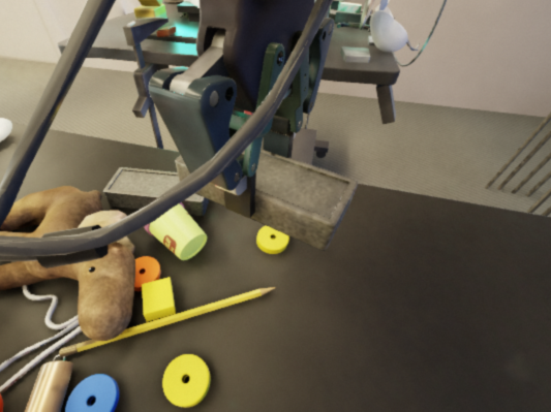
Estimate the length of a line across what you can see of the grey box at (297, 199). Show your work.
Real size ≈ 5.4 cm
Opposite edges: (286, 235), (310, 164)
Apparent size = √((310 - 286)² + (235 - 164)²) = 75 px
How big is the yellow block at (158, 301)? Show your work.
Real size ≈ 3.5 cm
Opposite edges: (153, 280), (162, 317)
Apparent size = √((162 - 153)² + (317 - 280)²) = 38 px
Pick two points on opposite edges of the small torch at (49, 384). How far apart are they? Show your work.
Real size ≈ 2.3 cm
Opposite edges: (36, 381), (66, 390)
Apparent size = √((66 - 36)² + (390 - 381)²) = 31 px
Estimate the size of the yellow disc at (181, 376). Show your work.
Real size ≈ 3.7 cm
Opposite edges: (169, 364), (203, 398)
Apparent size = √((203 - 169)² + (398 - 364)²) = 48 px
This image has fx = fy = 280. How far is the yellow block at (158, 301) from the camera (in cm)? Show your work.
Distance = focal length × real size / apparent size = 280 × 3.5 / 38 = 25.8 cm
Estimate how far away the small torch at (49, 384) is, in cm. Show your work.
Distance = focal length × real size / apparent size = 280 × 2.3 / 31 = 20.8 cm
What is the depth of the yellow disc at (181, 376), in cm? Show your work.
Distance = focal length × real size / apparent size = 280 × 3.7 / 48 = 21.6 cm
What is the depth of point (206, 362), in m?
0.24
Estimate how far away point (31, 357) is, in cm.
24.0
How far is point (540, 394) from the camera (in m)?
0.22
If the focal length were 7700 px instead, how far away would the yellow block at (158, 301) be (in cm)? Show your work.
Distance = focal length × real size / apparent size = 7700 × 3.5 / 38 = 709.2 cm
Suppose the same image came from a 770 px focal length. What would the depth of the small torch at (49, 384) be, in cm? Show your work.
Distance = focal length × real size / apparent size = 770 × 2.3 / 31 = 57.1 cm
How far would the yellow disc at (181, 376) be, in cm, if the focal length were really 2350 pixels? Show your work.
Distance = focal length × real size / apparent size = 2350 × 3.7 / 48 = 181.1 cm
